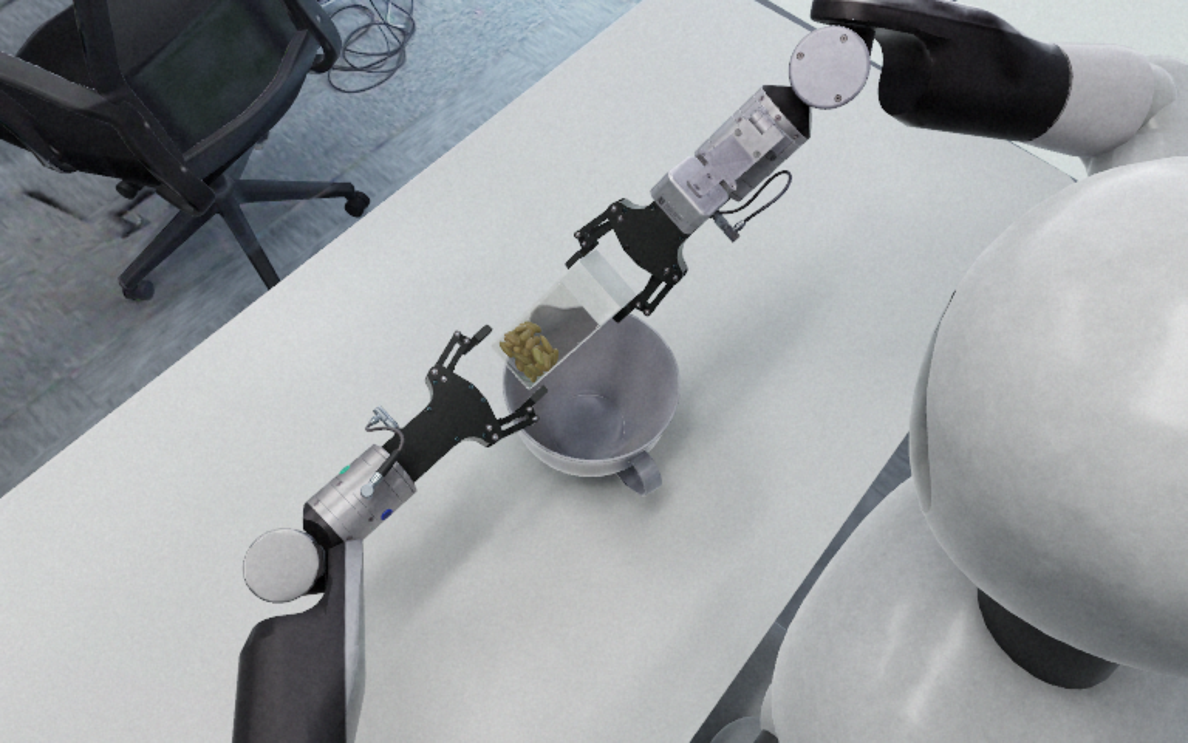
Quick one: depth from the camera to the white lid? 72.6 centimetres.
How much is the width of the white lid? 5.7 centimetres.
